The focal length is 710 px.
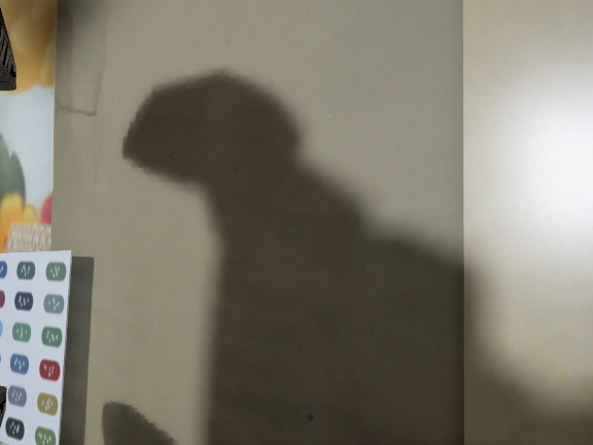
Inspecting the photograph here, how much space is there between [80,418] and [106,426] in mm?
12

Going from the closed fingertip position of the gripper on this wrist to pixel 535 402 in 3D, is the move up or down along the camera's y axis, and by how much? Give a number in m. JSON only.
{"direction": "down", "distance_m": 0.035}

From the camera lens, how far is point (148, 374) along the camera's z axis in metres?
0.213

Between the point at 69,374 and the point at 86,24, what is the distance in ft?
0.388

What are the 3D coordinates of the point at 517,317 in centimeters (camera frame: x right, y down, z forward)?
(4.9, 2.1, 15.8)

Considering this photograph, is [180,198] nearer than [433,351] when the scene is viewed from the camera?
No

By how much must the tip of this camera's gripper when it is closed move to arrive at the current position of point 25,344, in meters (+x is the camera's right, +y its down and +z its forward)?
(-0.012, 0.037, 0.041)

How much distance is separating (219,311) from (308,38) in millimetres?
80

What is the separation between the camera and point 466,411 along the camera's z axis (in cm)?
16.2

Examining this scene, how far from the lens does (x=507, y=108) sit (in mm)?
164

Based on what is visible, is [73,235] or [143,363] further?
[73,235]

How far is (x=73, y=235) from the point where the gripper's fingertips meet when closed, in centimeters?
4.1

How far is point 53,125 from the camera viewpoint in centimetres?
25.0

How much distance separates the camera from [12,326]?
0.793ft

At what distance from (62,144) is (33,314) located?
0.058 m

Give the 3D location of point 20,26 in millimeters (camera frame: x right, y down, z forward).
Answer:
(-104, -74, 264)

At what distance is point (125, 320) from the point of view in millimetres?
220

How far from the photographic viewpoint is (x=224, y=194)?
0.205 metres

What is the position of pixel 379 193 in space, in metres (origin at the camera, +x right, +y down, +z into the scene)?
(0.021, -0.007, 0.180)

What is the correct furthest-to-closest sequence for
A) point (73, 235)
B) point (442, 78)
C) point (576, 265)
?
point (73, 235) > point (442, 78) > point (576, 265)

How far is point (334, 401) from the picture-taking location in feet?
0.594

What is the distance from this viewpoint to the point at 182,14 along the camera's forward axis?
22.0 centimetres

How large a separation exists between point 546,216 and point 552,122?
0.021 metres

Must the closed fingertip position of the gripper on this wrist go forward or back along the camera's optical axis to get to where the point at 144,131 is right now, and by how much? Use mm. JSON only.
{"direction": "forward", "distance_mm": 29}

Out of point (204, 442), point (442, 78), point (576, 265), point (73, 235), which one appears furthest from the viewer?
point (73, 235)

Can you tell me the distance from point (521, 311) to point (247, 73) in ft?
0.330

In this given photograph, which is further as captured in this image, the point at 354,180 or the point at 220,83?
the point at 220,83
